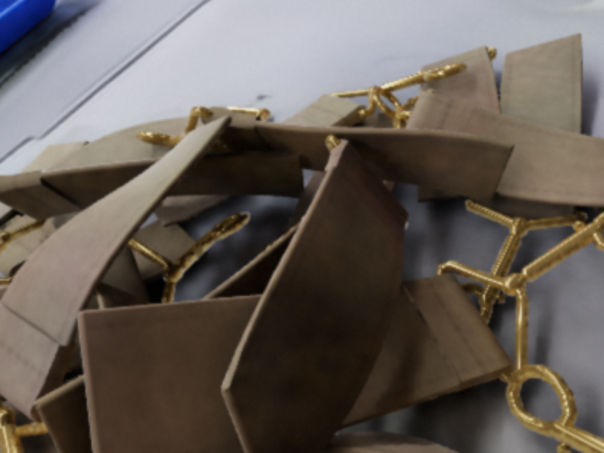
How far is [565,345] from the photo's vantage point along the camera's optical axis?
0.496 ft

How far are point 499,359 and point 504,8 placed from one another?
0.25 m

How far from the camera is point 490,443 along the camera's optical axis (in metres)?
0.14

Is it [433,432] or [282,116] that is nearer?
[433,432]

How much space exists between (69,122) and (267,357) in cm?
26.4

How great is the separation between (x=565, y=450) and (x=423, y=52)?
0.23 m

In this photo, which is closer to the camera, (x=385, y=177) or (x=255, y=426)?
(x=255, y=426)

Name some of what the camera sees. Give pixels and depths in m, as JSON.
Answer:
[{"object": "brown strap", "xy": [275, 392], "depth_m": 0.098}, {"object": "piled tan strap", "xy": [67, 192], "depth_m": 0.210}]

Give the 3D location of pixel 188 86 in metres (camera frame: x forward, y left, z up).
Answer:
(0.318, 0.067, 0.083)

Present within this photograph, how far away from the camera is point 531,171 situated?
183 millimetres

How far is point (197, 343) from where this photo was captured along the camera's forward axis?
0.366 feet

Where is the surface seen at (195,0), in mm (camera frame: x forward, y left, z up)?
(422, 84, 179)

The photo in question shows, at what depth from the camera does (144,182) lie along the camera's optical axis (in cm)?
17.4

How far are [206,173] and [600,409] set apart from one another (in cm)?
15.0

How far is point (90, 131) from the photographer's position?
30.0cm

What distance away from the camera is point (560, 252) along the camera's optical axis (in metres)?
0.15

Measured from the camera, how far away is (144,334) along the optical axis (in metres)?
0.11

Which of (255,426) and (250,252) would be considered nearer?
(255,426)
